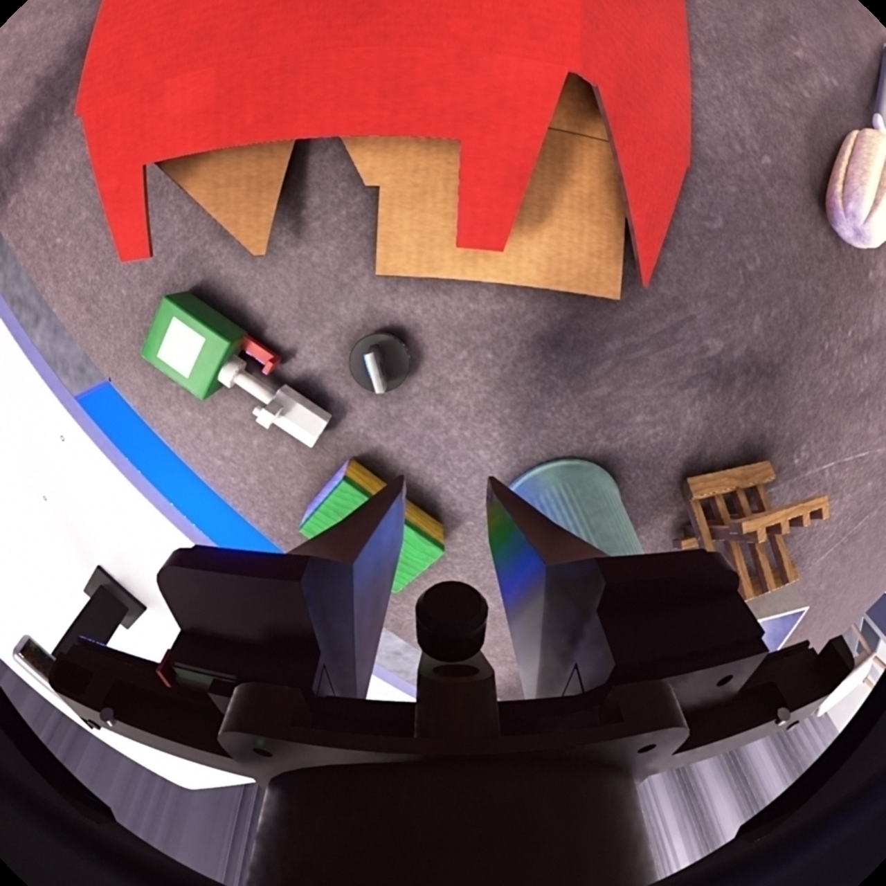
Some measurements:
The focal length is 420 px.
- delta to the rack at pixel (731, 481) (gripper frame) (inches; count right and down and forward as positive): [7.6, 2.0, 3.2]
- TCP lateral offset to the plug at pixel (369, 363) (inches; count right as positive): -1.3
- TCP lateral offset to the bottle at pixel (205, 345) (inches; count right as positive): -4.6
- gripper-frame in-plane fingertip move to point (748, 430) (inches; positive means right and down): [8.3, 0.8]
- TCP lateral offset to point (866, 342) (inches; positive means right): 13.6
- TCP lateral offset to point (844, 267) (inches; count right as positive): 11.5
